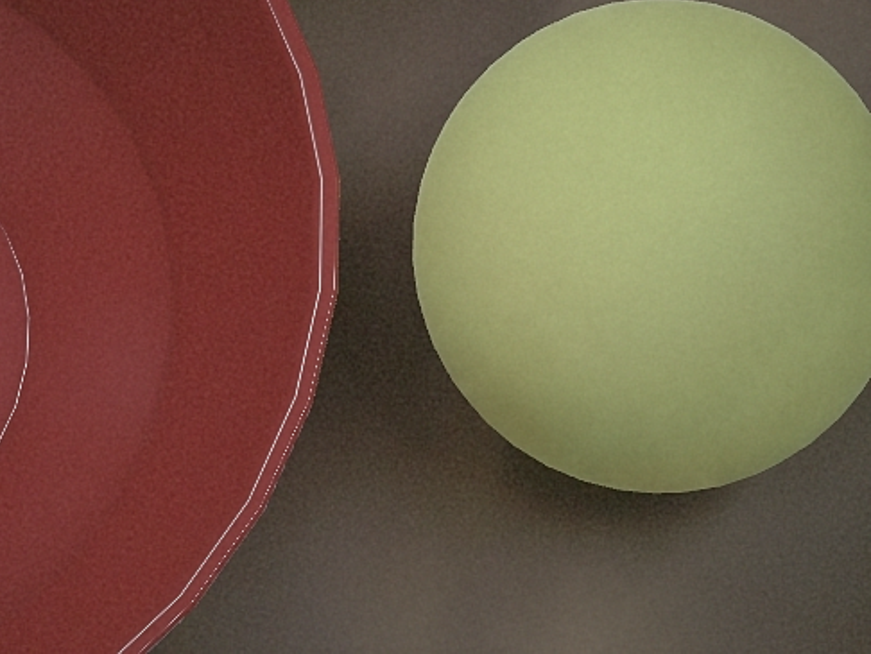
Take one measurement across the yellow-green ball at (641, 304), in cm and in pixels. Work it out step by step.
True span ≈ 6.4 cm
Edge pixels: (641, 0), (641, 492)
Apparent span = 492 - 0 = 492 px
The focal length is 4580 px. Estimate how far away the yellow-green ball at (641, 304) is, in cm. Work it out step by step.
Depth = focal length × true span / apparent span = 4580 × 6.4 / 492 = 59.6 cm
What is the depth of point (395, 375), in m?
0.643
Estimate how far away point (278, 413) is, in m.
0.593
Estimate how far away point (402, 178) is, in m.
0.653
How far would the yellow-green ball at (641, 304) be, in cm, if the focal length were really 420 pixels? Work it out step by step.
Depth = focal length × true span / apparent span = 420 × 6.4 / 492 = 5.5 cm
